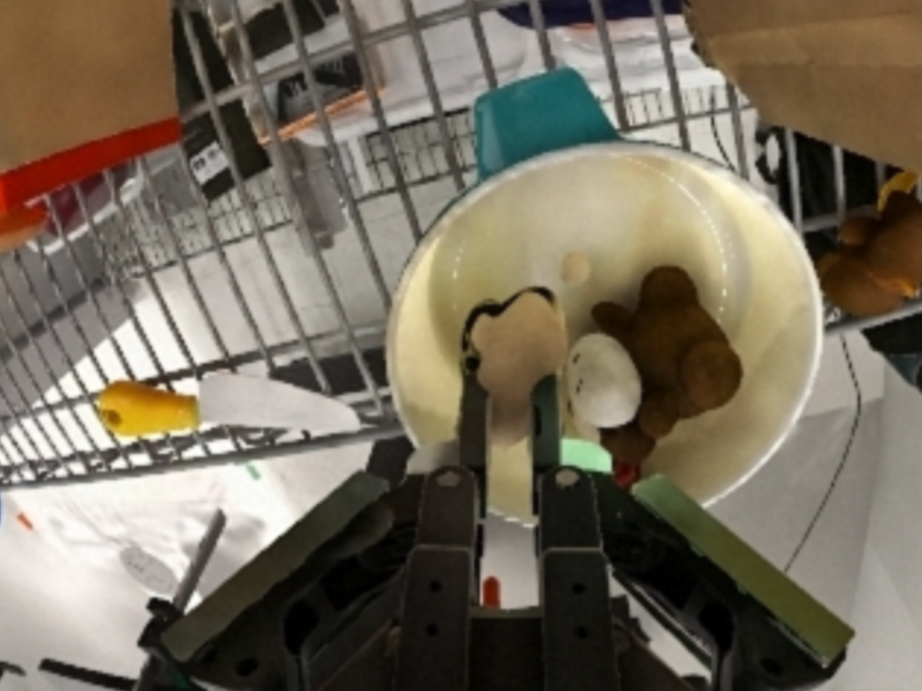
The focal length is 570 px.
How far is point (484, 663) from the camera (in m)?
0.087
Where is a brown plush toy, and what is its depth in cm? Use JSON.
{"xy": [856, 267], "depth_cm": 18.4}
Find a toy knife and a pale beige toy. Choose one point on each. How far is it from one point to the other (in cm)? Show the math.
Toy knife: pixel (253, 396), depth ≈ 22.5 cm
Pale beige toy: pixel (490, 341), depth ≈ 15.7 cm
Offset across the image ≈ 10.9 cm
Depth offset = 22.5 − 15.7 = 6.8 cm
Distance = √(offset across the image² + depth offset²) = √(10.9² + 6.8²) = 12.8 cm
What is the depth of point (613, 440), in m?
0.188
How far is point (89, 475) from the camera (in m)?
0.256
